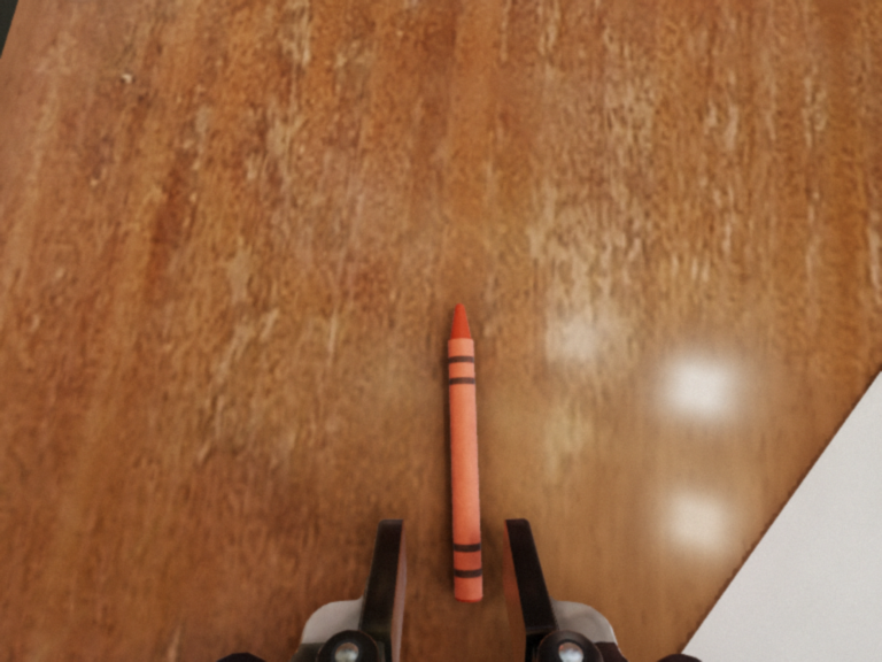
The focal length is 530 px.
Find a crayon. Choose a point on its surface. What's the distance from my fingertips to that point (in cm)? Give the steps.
Where the fingertips would meet: pixel (453, 546), depth ≈ 14.6 cm
Crayon: pixel (458, 383), depth ≈ 15.9 cm
Forward = object depth - fingertip depth = 15.9 - 14.6 = 1.3 cm
Right of the fingertips ≈ 0.2 cm
Down from the fingertips ≈ -4.4 cm
Total distance = √(forward² + right² + down²) = √(1.3² + 0.2² + (-4.4)²) = 4.6 cm
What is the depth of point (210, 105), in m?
0.191
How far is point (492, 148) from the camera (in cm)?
18.5
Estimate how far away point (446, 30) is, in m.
0.196
